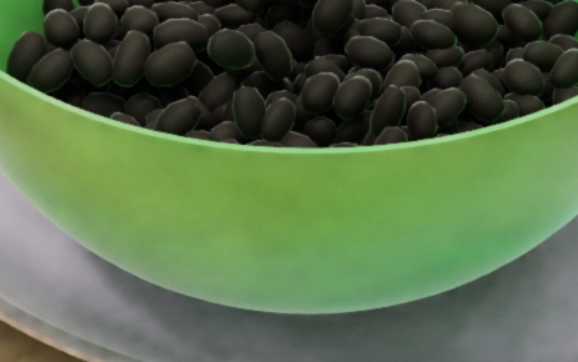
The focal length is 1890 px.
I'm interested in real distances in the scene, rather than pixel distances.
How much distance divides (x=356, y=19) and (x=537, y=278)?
0.06 metres

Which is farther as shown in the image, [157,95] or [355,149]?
[157,95]

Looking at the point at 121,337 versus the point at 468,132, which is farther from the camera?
the point at 121,337

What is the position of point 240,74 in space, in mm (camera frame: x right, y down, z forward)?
(-10, -21, 373)

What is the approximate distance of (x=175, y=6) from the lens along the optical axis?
1.254 feet

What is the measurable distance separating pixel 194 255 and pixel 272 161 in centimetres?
3.3

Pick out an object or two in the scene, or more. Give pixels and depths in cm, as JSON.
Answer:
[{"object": "black beans", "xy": [184, 116], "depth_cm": 36.5}]

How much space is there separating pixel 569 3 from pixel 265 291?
10.9 cm

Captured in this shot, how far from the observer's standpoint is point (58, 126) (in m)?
0.30

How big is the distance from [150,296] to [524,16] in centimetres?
9.5

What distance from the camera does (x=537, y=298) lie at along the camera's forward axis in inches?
14.31

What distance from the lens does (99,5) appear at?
37.8 cm

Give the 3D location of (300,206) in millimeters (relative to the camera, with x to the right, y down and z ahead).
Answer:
(2, 4, 299)

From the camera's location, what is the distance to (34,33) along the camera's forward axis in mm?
375

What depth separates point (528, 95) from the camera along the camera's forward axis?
0.37 m

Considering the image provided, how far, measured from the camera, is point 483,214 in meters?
0.31

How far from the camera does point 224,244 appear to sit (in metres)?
0.31

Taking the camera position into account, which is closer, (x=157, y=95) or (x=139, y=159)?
(x=139, y=159)
